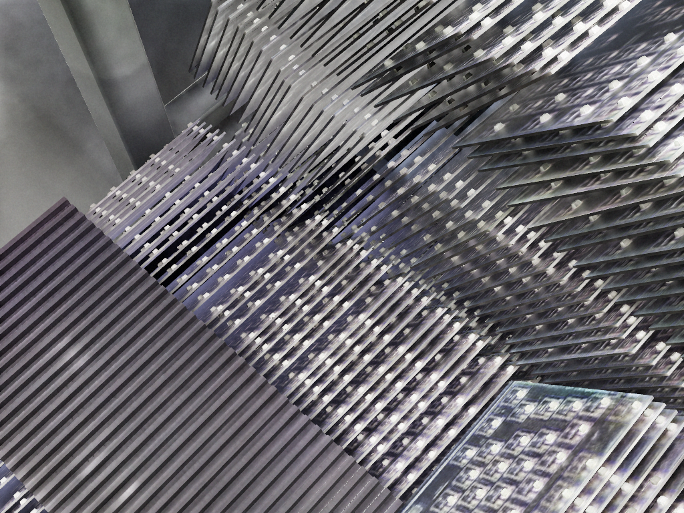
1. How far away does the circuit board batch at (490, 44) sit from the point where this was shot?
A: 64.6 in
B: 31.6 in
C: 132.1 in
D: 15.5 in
D
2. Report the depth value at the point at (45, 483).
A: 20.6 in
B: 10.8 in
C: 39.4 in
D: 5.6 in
A
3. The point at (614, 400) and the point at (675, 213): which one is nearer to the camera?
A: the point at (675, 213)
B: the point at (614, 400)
A
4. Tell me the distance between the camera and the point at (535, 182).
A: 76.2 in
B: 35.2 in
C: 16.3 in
C
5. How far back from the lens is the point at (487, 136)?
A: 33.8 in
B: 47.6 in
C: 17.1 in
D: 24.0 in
C
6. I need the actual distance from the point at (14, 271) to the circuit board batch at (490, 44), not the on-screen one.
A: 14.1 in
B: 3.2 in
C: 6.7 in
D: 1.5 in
A
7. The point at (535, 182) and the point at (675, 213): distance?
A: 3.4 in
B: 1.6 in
A
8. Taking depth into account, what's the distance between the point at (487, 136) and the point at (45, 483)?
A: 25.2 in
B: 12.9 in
B
